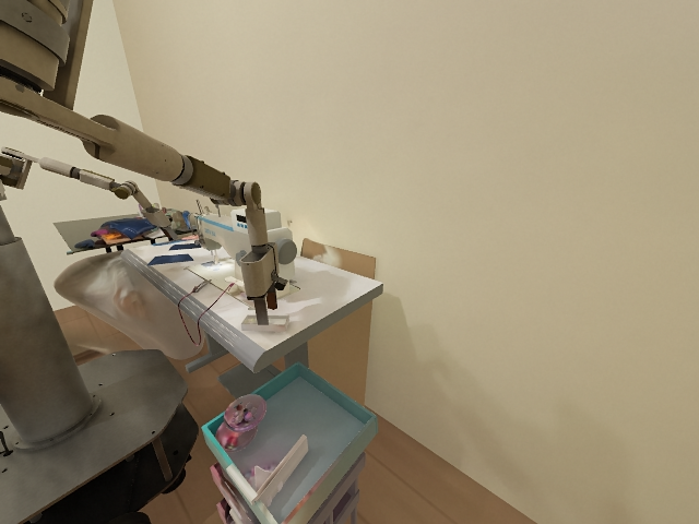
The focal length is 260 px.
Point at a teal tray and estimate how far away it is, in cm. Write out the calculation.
Location: (271, 433)
Edges: (255, 390), (334, 488)
Apparent size = √((334 − 255)² + (488 − 390)²) = 126 px
True size ≈ 31.9 cm
Distance = focal length × true size / apparent size = 260 × 31.9 / 126 = 65.8 cm
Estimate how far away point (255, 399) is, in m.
0.712
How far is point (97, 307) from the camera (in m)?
1.397
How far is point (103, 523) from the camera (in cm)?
75.4
